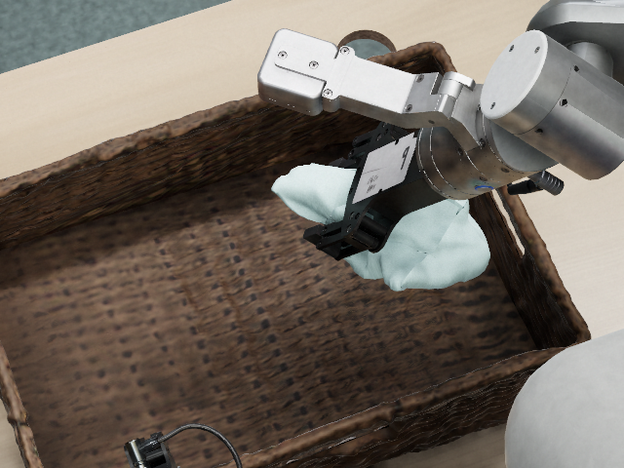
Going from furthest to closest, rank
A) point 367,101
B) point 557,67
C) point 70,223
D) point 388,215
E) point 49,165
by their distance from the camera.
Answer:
point 70,223
point 49,165
point 388,215
point 367,101
point 557,67

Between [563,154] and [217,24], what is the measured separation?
52.4 centimetres

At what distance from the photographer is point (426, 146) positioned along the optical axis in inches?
49.98

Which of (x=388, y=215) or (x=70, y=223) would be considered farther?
(x=70, y=223)

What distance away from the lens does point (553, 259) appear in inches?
61.86

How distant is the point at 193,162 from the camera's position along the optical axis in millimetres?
1536

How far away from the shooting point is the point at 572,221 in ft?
5.200

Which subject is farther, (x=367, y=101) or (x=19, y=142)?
(x=19, y=142)

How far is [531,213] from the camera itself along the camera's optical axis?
5.206 ft

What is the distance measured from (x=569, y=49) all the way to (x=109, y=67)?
525 millimetres

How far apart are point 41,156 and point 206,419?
0.251 metres

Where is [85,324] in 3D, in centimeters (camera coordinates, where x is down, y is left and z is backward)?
(6.7, 16.7, -152.8)

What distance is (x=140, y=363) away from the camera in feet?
4.982

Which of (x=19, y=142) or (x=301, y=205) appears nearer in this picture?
(x=301, y=205)

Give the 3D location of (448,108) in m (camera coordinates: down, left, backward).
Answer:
(-0.074, -0.081, -1.222)

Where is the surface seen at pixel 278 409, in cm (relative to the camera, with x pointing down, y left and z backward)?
(12.8, 2.5, -150.9)

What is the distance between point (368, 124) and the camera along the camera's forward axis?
1584 mm

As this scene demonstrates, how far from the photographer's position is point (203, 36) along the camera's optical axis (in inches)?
64.57

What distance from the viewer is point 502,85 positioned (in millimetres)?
1181

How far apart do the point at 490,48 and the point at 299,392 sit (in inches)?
13.03

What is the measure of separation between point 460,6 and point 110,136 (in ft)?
0.987

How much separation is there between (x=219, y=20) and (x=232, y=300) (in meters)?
0.243

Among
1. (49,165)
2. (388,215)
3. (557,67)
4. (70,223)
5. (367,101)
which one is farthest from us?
(70,223)
